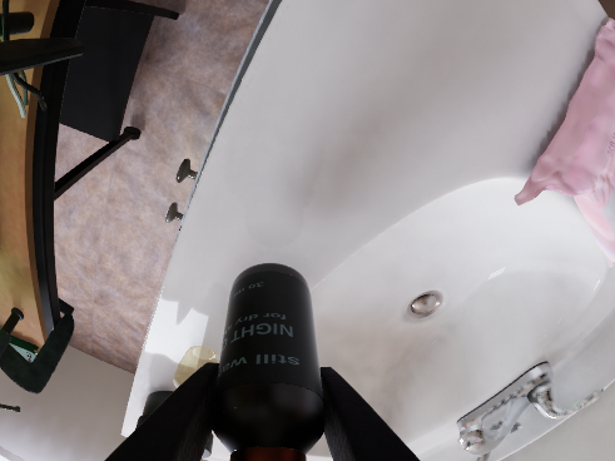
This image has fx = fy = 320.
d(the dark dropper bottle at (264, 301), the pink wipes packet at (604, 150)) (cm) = 17
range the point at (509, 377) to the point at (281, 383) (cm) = 34
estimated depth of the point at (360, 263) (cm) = 32
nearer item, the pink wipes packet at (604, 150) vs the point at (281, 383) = point at (281, 383)
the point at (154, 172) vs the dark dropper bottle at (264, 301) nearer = dark dropper bottle at (264, 301)
